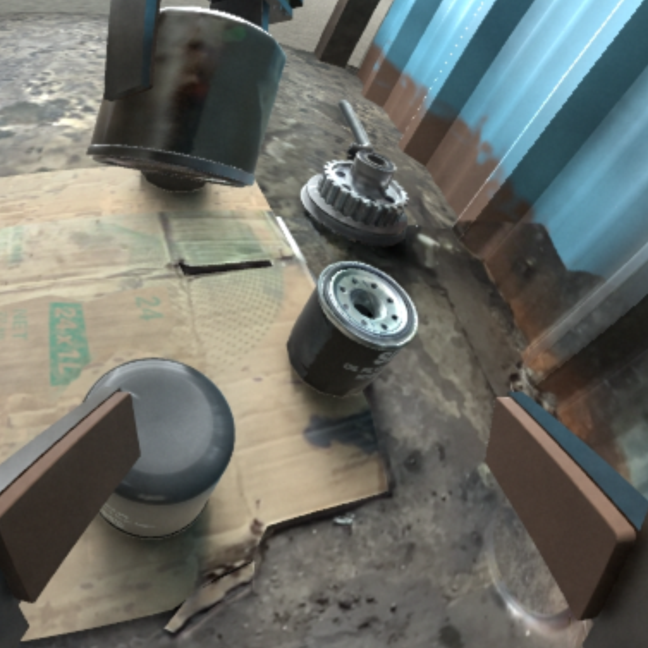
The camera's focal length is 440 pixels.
What distance separates the grey gear pulley located at (353, 200) from the camera? Use centimetres.

39.1

Checking: how far is the surface at (76, 165) from the grey gear pulley located at (353, 200)? Use centimetres.

25.5

Quick sanity check: the worn oil filter located at (203, 57) more than 9 cm out from the camera? (yes/no)

Yes.

What's the as-the-crow-flies distance from the worn oil filter located at (203, 57) to the surface at (270, 93)? Use centimetres.

3.2

